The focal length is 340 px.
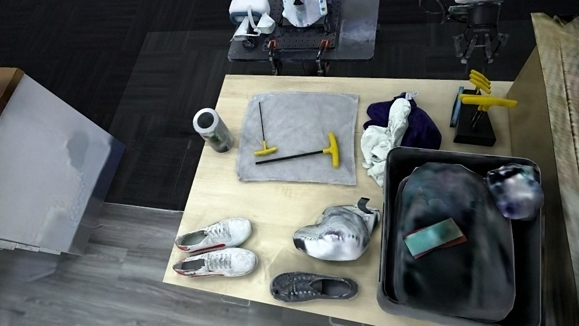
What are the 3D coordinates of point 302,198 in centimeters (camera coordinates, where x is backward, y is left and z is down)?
(-111.4, -4.3, 11.5)

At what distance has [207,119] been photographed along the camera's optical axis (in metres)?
1.181

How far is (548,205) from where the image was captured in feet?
2.556

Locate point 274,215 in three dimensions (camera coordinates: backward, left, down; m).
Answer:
(-1.110, 0.048, 0.171)

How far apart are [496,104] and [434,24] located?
1712mm

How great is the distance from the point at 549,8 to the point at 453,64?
28.96 inches

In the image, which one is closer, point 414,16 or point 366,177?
point 366,177

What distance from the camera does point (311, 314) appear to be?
5.792 ft

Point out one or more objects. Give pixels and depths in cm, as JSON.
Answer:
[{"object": "headset", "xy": [243, 17], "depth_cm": 147.3}, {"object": "white cloth", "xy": [394, 132], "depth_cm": 102.0}, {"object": "large hex key", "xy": [495, 101], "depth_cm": 89.5}, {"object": "grey towel", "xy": [292, 131], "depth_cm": 121.9}, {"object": "white shoe", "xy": [239, 266], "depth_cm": 102.6}]

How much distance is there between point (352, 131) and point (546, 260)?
62.6cm

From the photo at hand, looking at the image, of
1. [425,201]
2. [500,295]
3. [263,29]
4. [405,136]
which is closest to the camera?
[500,295]

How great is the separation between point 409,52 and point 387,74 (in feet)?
0.737

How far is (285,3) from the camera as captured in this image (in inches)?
53.38

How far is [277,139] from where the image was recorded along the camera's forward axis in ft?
4.000

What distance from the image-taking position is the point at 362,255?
1006 mm

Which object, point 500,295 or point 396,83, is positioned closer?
point 500,295

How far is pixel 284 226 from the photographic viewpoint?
1089mm

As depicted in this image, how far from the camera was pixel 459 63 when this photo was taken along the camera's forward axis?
218.6 centimetres
